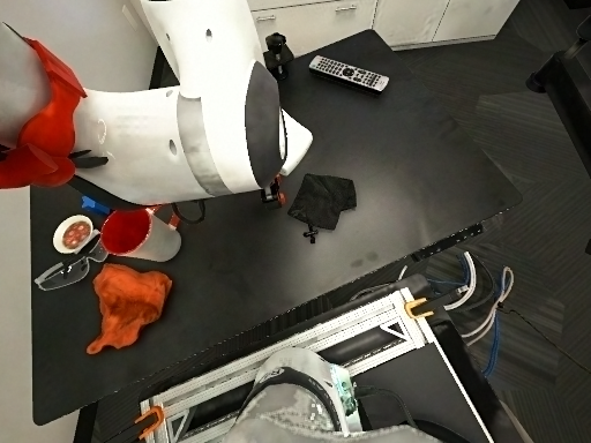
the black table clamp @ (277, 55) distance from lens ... 58.9 centimeters
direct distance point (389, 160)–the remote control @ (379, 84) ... 20.1 centimeters
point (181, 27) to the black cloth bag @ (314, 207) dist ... 35.6 centimeters
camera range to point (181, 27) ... 16.3 centimeters
